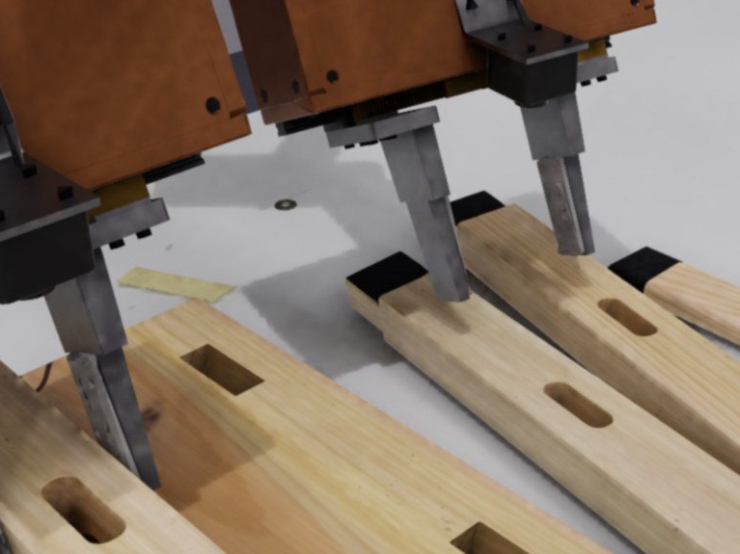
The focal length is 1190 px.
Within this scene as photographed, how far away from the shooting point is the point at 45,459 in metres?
0.311

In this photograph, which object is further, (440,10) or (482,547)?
(440,10)

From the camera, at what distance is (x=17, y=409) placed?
33.1 centimetres

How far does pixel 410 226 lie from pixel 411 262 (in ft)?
0.227

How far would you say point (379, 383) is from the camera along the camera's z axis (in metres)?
0.458

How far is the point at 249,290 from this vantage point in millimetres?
524

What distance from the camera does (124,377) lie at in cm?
30.9

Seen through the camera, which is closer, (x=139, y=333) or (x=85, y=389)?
(x=85, y=389)

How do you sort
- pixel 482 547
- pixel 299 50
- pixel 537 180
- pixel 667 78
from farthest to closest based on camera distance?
pixel 667 78 → pixel 537 180 → pixel 299 50 → pixel 482 547

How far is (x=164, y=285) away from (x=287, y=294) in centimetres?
5.6

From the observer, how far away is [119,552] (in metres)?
0.280

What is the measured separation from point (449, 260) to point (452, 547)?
126 mm

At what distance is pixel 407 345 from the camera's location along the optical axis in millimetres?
463

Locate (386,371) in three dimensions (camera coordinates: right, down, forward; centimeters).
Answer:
(0.6, 3.7, 46.5)

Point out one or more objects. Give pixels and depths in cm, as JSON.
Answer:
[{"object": "wooden crossbar", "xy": [653, 274], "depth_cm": 50.2}, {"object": "yellow paper strip", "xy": [205, 288], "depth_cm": 52.3}]

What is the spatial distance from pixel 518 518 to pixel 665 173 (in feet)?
1.029

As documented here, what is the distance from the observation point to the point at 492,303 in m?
0.508

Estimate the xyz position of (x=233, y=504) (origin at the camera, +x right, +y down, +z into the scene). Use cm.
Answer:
(-4.1, 6.9, 35.9)
